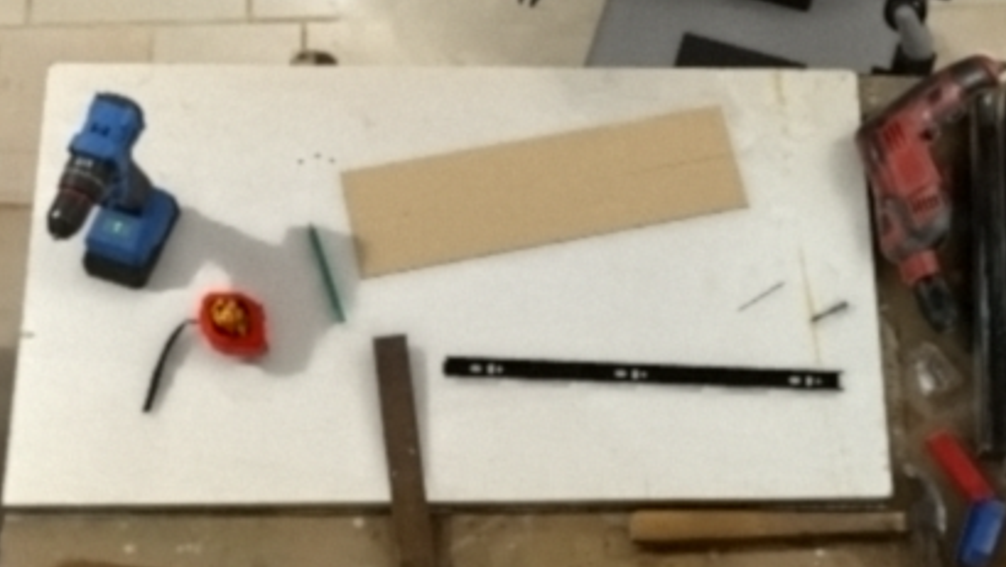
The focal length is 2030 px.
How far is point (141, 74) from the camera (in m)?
2.37
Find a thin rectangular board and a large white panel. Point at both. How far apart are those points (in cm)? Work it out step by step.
Thin rectangular board: pixel (462, 209), depth ≈ 232.1 cm
Large white panel: pixel (77, 447), depth ≈ 216.8 cm
Gap across the image ≈ 47.2 cm
Depth gap = 232.1 - 216.8 = 15.3 cm
Distance = √(gap across the image² + depth gap²) = √(47.2² + 15.3²) = 49.6 cm
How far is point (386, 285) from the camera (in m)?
2.28
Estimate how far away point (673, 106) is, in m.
2.40
